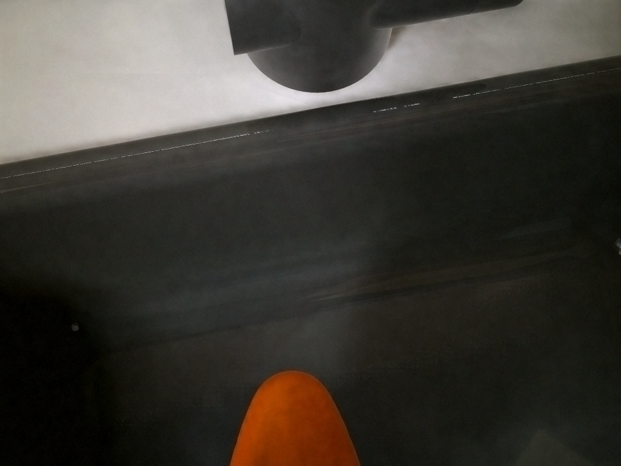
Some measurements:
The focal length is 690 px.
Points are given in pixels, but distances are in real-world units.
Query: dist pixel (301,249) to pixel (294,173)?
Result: Around 4.3 centimeters.
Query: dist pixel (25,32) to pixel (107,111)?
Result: Around 2.9 centimeters.
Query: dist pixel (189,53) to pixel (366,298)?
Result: Around 9.1 centimeters.
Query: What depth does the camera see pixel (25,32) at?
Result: Around 16.5 centimeters.
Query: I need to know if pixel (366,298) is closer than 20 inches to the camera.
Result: Yes.
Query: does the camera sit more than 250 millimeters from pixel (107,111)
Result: No.
